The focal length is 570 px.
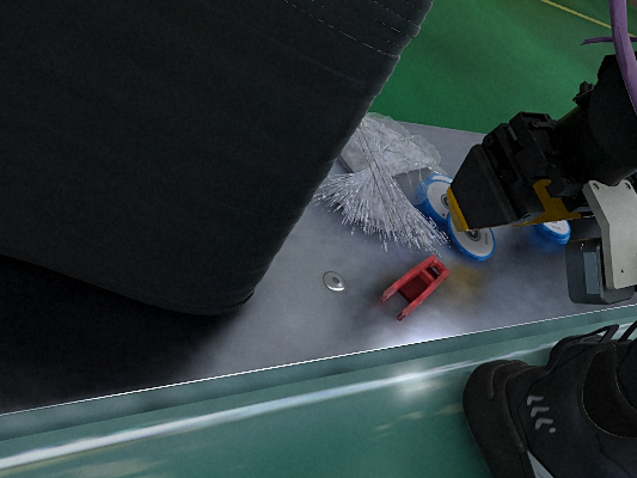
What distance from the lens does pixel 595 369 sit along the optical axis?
34.7 centimetres

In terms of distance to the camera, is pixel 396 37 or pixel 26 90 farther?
pixel 26 90

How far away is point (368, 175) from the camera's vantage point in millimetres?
439

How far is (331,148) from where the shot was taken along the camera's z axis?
0.23 m

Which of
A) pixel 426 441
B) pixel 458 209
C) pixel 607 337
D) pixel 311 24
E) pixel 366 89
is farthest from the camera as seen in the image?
pixel 458 209

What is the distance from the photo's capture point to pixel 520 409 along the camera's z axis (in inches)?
13.31

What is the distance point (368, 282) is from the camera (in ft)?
1.25

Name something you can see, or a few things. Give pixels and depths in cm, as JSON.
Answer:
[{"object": "red plastic clip", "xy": [414, 286], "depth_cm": 39.5}]

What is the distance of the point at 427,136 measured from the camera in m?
0.56

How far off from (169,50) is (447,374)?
0.29 meters

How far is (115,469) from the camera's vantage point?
10.11 inches

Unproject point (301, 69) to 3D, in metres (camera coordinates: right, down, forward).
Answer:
(-0.006, -0.057, 0.191)

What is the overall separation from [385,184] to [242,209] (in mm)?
210

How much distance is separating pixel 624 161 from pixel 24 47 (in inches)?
10.51

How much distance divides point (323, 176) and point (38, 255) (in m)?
0.14

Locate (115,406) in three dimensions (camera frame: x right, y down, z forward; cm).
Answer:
(-9.3, 7.7, 26.1)

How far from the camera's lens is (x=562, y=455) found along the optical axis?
1.019ft
